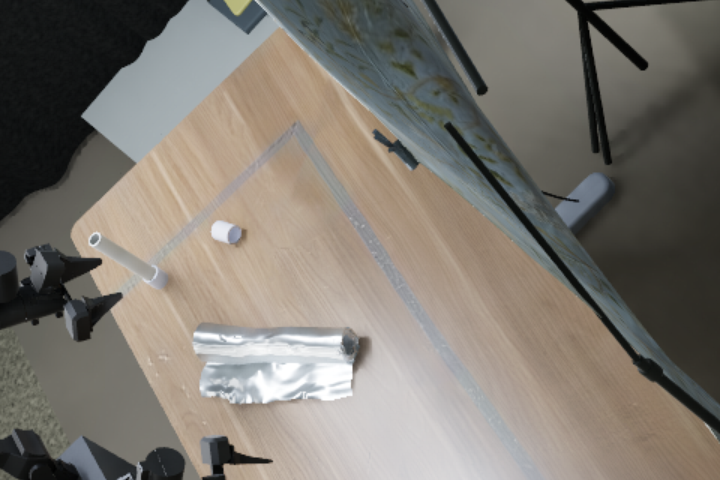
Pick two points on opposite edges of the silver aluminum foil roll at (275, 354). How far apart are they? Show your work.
True size ≈ 11.9 cm
Endpoints: (274, 400), (276, 327)
Size in pixels = √((276 - 274)² + (400 - 327)²) = 73 px
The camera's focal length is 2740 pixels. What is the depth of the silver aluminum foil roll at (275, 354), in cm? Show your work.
Depth = focal length × true size / size in pixels = 2740 × 11.9 / 73 = 446.7 cm
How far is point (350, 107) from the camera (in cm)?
461.4
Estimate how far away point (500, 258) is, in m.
4.277
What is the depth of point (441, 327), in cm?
429.6
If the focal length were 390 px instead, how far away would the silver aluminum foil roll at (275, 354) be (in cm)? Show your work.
Depth = focal length × true size / size in pixels = 390 × 11.9 / 73 = 63.6 cm
